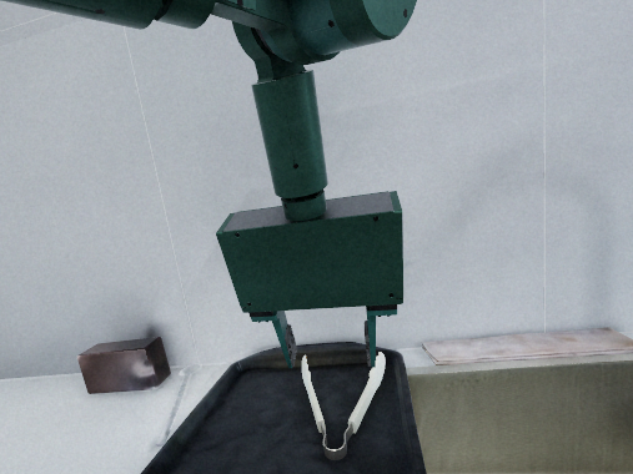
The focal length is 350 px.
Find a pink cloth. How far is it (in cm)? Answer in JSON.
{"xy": [617, 341], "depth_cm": 50.0}
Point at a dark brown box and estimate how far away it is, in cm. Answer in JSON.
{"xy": [117, 372], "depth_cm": 60.1}
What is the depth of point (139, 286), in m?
0.659
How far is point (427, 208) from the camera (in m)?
0.541
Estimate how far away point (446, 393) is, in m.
0.509
